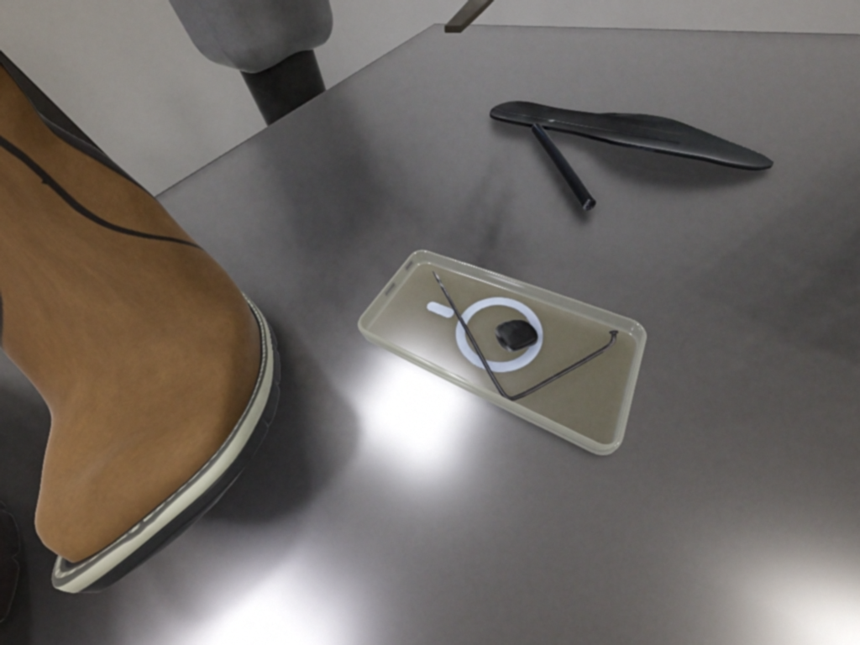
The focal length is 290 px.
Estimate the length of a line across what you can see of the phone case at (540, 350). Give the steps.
Physical size ≈ 16.5 cm
Edges: (392, 277), (633, 396)
Size in the image = √((633 − 392)² + (396 − 277)²) = 269 px
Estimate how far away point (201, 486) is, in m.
0.101
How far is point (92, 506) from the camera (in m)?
0.097
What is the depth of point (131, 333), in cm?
13.7
